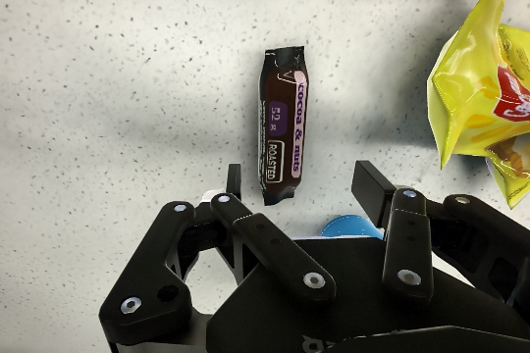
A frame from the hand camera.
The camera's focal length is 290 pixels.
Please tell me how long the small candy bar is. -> 12.4 centimetres
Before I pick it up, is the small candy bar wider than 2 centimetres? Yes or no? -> yes
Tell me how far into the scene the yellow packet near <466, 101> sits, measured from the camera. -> 17.1 centimetres
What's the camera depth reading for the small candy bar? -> 20.7 centimetres
